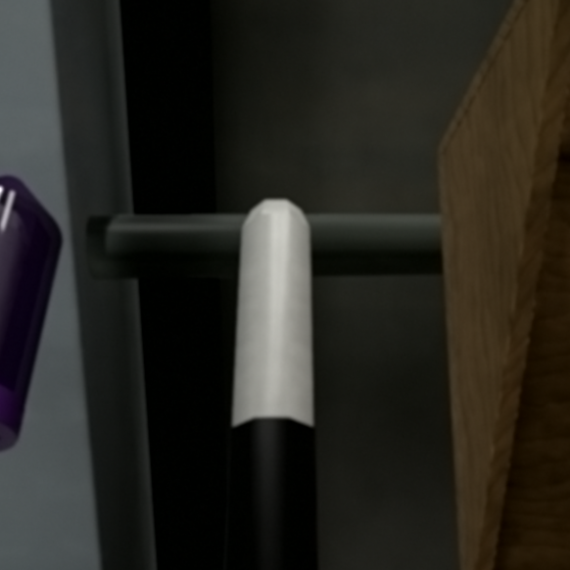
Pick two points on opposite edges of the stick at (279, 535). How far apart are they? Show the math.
Real span ≈ 1.6 cm
Endpoints: (224, 535), (318, 535)
Span in the image = 318 − 224 = 94 px
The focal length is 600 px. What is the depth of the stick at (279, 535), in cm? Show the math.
Distance = focal length × real span ÷ span in the image = 600 × 1.6 ÷ 94 = 10.2 cm
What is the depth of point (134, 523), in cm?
53.3
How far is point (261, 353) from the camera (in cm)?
11.3
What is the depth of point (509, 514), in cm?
17.3
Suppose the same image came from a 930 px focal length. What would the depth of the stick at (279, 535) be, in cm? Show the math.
Distance = focal length × real span ÷ span in the image = 930 × 1.6 ÷ 94 = 15.8 cm
